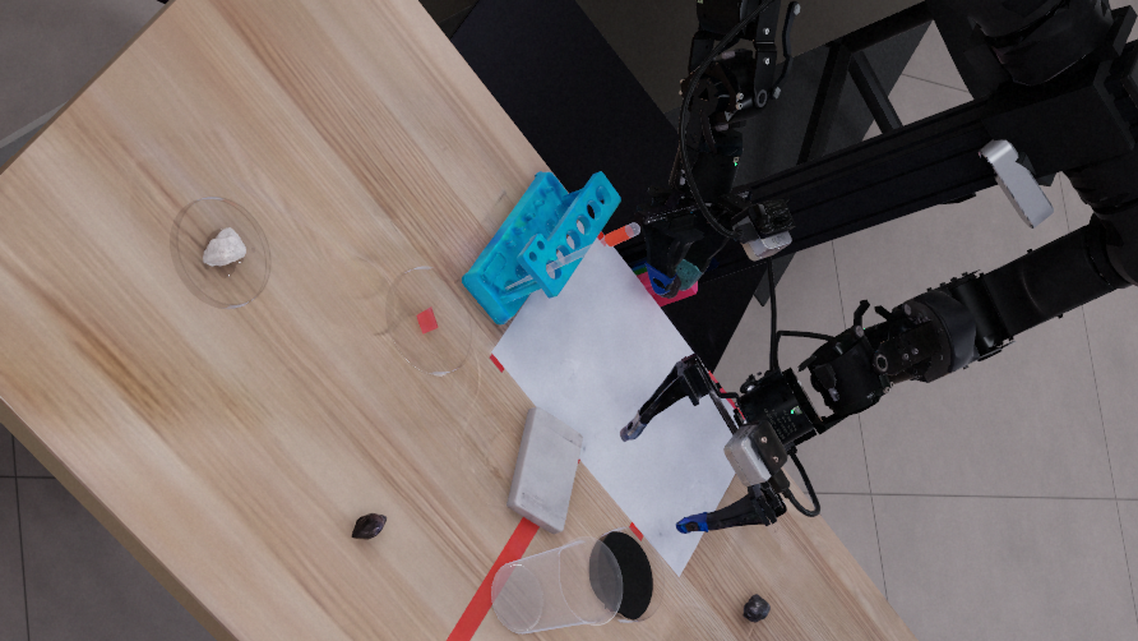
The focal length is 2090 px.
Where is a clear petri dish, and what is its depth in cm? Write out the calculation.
Position in the image: (194, 220)
Edge pixels: (194, 200), (246, 303)
Size in the image = sqrt((246 - 194)**2 + (303 - 200)**2) = 115 px
Physical size ~ 9.2 cm
Depth = focal length * physical size / size in the image = 2090 * 9.2 / 115 = 167.2 cm
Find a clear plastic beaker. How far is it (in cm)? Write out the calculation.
Position in the image: (522, 586)
Edge pixels: (491, 591), (622, 577)
Size in the image = sqrt((622 - 491)**2 + (591 - 577)**2) = 132 px
Physical size ~ 11.5 cm
Depth = focal length * physical size / size in the image = 2090 * 11.5 / 132 = 182.1 cm
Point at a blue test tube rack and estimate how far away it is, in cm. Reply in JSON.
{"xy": [518, 250], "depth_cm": 191.8}
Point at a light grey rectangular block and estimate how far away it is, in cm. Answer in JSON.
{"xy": [541, 457], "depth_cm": 188.7}
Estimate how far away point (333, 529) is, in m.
1.71
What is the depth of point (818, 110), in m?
3.49
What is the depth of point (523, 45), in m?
2.35
